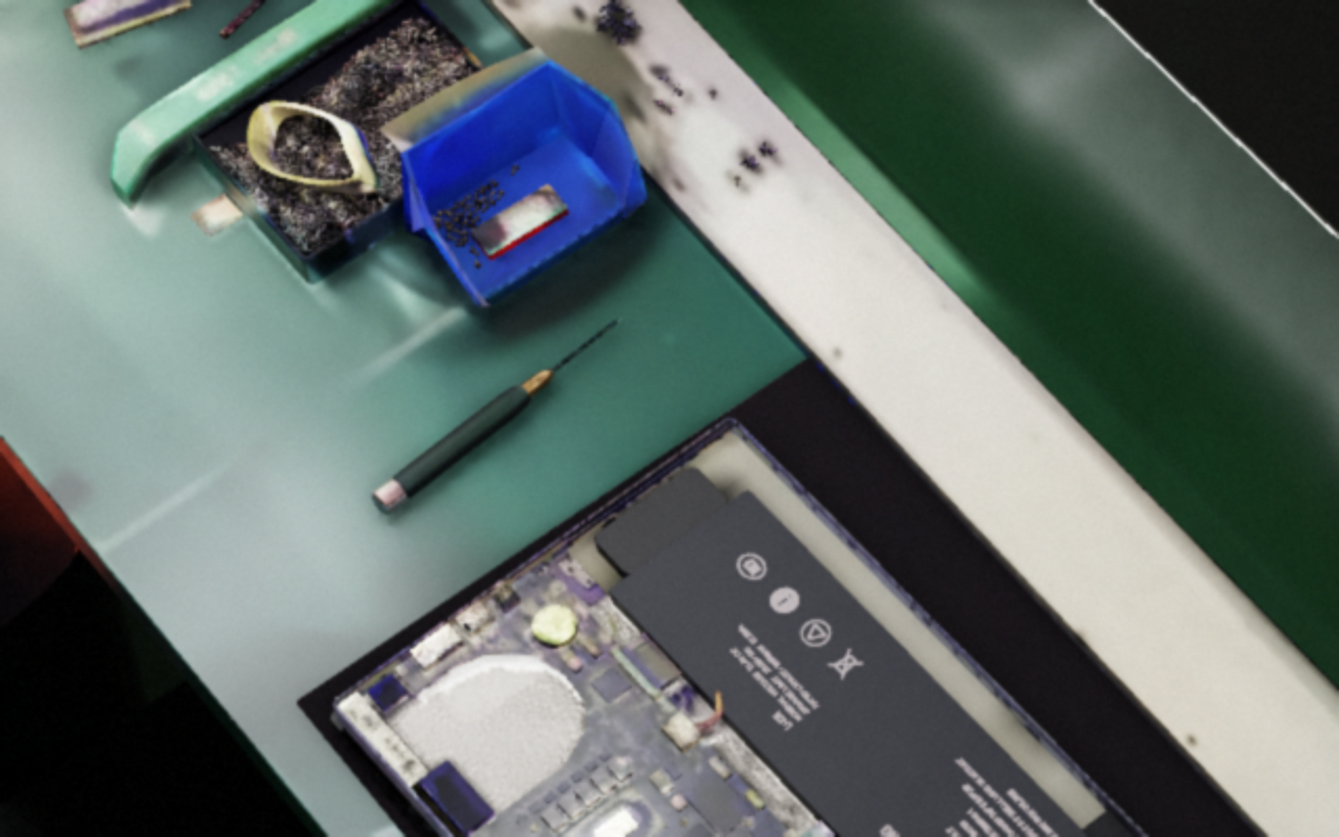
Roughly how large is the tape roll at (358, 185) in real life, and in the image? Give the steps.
Physical span ≈ 6.8 cm
Edge pixels: (249, 126), (376, 169)
Apparent span = √((376 - 249)² + (169 - 126)²) = 134 px
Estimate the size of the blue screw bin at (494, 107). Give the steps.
Physical span ≈ 12.0 cm
Edge pixels: (410, 233), (614, 100)
Apparent span = √((614 - 410)² + (233 - 100)²) = 244 px
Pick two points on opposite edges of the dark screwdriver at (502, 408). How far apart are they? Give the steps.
Physical span ≈ 15.6 cm
Edge pixels: (376, 506), (620, 318)
Apparent span = √((620 - 376)² + (506 - 318)²) = 308 px
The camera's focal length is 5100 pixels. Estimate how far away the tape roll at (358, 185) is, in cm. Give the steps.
Distance from the camera = focal length · physical span / apparent span = 5100 · 6.8 / 134 = 258.8 cm
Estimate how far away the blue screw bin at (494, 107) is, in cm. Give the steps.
Distance from the camera = focal length · physical span / apparent span = 5100 · 12.0 / 244 = 250.8 cm
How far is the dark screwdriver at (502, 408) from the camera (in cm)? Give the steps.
Distance from the camera = focal length · physical span / apparent span = 5100 · 15.6 / 308 = 258.3 cm
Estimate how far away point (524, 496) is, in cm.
245.5
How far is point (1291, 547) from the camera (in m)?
2.42
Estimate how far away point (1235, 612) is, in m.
2.37
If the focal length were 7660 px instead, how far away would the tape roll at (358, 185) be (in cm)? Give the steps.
Distance from the camera = focal length · physical span / apparent span = 7660 · 6.8 / 134 = 388.7 cm
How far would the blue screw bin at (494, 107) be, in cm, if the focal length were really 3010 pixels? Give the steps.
Distance from the camera = focal length · physical span / apparent span = 3010 · 12.0 / 244 = 148.0 cm
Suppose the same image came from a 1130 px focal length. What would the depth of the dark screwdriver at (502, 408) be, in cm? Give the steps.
Distance from the camera = focal length · physical span / apparent span = 1130 · 15.6 / 308 = 57.2 cm
